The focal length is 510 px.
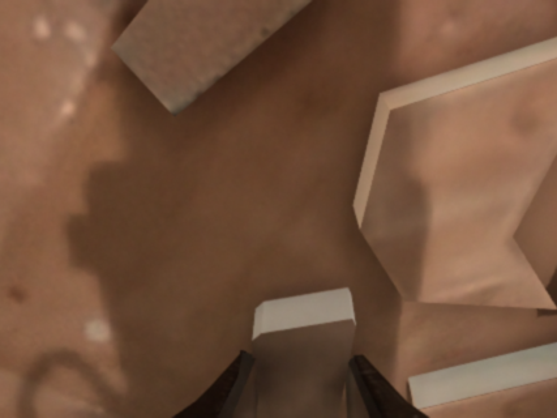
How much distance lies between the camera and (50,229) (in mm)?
135

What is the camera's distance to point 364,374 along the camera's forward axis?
12.1 cm

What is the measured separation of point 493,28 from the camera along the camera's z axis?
11.0 cm

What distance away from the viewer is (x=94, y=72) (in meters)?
0.12

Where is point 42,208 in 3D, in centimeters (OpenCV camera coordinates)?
(-6.0, 0.0, 13.2)

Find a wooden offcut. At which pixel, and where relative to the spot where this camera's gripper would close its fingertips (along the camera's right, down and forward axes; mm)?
(481, 140), offset (39, -54, -30)

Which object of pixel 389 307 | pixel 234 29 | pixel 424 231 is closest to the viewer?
pixel 234 29

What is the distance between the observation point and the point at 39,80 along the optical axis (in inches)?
4.55

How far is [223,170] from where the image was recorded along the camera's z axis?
0.13 metres

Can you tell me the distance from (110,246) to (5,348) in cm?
5.1

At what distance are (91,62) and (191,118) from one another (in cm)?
2.4

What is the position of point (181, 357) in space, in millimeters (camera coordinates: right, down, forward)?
(-30, 46, 157)

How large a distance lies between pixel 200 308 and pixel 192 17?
0.273 feet

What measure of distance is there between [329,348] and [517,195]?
0.06 metres

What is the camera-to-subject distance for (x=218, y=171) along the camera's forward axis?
12.7 centimetres

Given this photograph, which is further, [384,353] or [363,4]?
[384,353]

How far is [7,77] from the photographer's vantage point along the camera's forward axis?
0.12m

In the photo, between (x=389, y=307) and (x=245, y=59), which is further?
(x=389, y=307)
